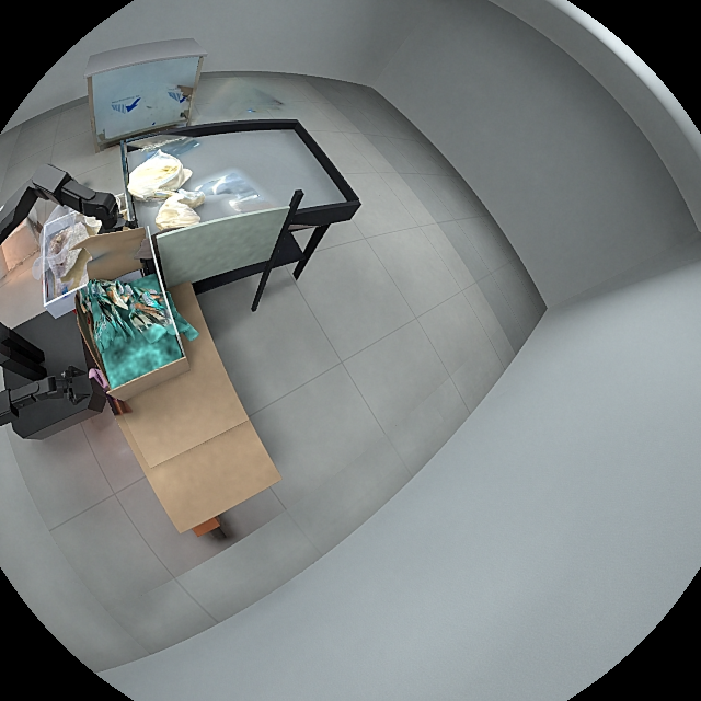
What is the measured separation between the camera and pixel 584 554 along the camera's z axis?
53.2 cm

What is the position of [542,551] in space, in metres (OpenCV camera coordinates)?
(0.696, 0.728, 0.676)

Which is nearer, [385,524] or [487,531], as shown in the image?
[487,531]

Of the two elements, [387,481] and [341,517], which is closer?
[341,517]

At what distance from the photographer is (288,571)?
4.301 ft

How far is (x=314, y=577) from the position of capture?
123.7 centimetres

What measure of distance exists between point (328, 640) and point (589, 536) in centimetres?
109.0

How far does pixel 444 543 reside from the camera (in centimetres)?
105.6

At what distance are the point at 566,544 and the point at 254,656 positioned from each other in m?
1.41

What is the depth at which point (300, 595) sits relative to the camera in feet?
3.66

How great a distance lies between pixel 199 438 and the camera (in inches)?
34.16

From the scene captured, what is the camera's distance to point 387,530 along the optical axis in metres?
1.41

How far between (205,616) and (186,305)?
1.75 m

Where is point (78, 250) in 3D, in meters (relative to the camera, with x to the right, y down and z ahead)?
(-1.056, -0.389, 0.689)

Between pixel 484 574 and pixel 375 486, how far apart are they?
1.04 meters

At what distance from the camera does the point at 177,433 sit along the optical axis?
83.6 centimetres
